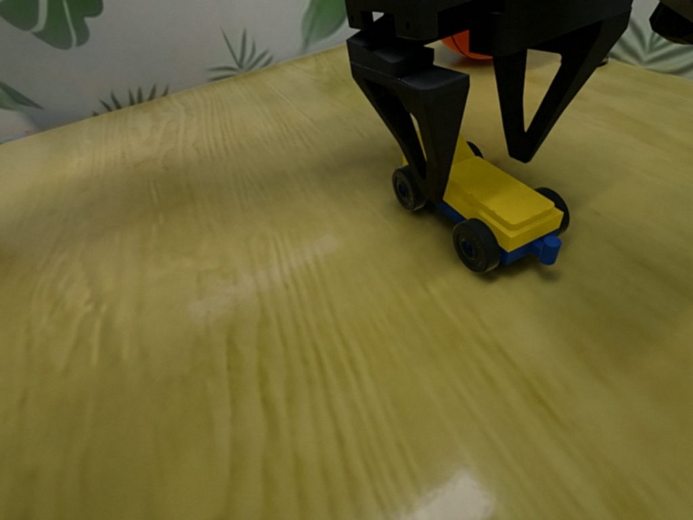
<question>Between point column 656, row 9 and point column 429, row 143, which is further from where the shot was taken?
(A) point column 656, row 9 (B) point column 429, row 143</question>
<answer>(B) point column 429, row 143</answer>
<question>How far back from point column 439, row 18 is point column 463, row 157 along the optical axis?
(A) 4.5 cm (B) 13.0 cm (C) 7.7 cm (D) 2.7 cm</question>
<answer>(A) 4.5 cm</answer>
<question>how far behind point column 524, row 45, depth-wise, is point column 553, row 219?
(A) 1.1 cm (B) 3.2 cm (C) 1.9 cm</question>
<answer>(B) 3.2 cm</answer>
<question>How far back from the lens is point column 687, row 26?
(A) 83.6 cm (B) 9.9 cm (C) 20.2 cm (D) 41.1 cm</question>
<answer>(B) 9.9 cm</answer>
